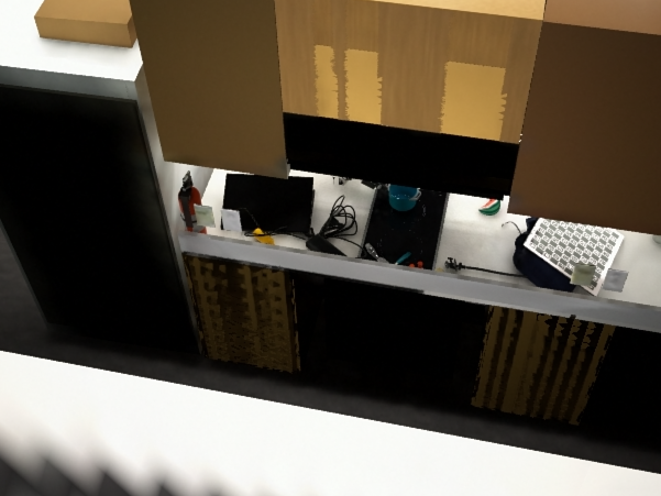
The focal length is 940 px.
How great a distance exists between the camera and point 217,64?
9.501 ft

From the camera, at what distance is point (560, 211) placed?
305.3 centimetres

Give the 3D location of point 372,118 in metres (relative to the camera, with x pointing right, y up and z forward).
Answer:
(0.132, 0.410, 2.962)

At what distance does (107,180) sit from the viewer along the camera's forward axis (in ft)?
11.433

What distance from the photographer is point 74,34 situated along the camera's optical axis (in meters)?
3.180

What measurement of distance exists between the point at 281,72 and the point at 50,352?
7.261 ft

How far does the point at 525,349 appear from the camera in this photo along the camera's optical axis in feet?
12.067

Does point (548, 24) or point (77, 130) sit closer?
point (548, 24)

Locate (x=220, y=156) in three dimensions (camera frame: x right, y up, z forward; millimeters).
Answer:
(-377, 313, 3213)

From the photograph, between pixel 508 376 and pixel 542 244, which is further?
pixel 508 376

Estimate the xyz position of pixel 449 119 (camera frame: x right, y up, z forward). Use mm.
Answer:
(374, 405, 2953)

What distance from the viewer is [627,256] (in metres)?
3.611

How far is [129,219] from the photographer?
3.645m

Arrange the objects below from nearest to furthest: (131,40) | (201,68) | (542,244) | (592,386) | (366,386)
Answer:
(201,68), (131,40), (542,244), (592,386), (366,386)

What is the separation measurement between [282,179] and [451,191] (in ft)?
2.941

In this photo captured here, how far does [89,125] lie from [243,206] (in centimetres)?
73.2

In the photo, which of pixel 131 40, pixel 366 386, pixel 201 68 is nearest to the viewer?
pixel 201 68

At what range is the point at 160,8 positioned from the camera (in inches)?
109.33

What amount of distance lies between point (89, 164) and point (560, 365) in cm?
197.3

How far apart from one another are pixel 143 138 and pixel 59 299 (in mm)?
1271

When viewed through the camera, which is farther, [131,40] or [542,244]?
[542,244]

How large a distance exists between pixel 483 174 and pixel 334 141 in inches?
19.29

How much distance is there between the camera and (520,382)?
387.4cm
